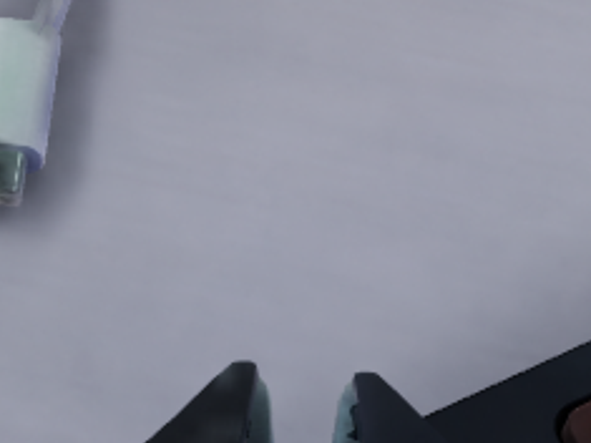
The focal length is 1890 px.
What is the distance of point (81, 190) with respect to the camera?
266 mm

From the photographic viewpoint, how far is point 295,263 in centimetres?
26.4

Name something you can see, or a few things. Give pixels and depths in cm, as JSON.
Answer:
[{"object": "white cable connector", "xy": [3, 46], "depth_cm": 26.6}]

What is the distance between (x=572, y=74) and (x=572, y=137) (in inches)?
0.44

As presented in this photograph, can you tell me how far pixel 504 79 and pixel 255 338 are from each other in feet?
0.19

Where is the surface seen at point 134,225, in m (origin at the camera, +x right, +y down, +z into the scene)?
(-0.022, 0.001, 0.264)

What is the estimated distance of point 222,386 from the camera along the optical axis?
10.7 centimetres

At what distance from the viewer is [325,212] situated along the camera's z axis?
0.27 meters

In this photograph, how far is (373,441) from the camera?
101 millimetres

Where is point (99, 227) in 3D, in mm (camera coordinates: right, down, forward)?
(-27, 1, 263)

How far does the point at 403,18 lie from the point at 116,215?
55mm

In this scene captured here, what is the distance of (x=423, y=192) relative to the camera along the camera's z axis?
0.27 metres

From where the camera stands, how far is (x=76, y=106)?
273mm

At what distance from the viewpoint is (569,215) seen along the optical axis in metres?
0.27
